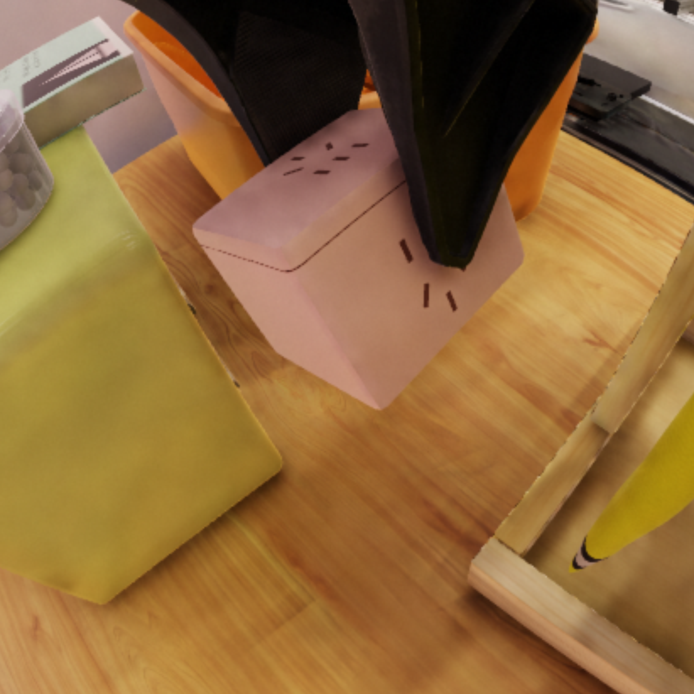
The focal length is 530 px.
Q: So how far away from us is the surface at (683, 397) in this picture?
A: 0.288 metres.
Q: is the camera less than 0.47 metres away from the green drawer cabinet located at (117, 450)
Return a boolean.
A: True
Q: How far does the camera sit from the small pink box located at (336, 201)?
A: 0.117 metres.
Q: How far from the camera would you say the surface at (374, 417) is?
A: 0.327 metres.
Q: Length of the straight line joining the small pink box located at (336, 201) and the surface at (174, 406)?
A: 0.137 metres.
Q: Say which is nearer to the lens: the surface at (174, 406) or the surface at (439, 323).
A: The surface at (439, 323).
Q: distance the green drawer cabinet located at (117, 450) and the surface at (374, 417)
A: 0.164 metres.
